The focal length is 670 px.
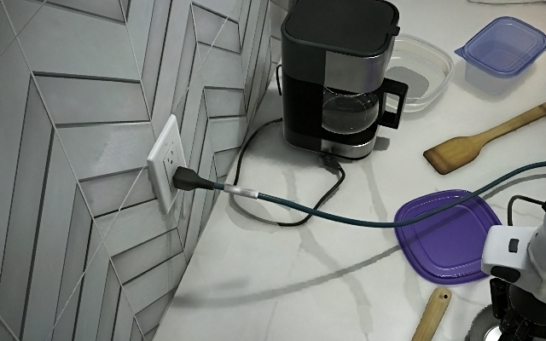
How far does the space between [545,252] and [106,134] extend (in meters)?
0.49

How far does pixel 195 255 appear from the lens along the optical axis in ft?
3.57

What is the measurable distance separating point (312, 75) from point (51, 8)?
562mm

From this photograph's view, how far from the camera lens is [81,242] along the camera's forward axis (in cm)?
71.4

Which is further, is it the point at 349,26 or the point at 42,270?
the point at 349,26

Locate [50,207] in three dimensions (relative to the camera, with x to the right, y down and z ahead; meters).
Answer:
(-0.210, 0.035, 0.635)

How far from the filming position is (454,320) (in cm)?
100.5

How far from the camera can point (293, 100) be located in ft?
3.70

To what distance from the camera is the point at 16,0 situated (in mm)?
517

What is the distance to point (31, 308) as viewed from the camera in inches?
25.36

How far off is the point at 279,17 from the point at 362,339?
0.63m

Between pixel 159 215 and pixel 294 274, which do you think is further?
pixel 294 274

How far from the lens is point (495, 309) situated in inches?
35.86

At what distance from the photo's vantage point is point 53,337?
0.70m

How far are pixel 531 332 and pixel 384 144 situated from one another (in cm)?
46.6

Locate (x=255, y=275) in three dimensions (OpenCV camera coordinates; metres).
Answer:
(-0.028, 0.166, 1.062)

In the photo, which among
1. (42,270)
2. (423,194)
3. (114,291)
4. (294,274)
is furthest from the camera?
(423,194)
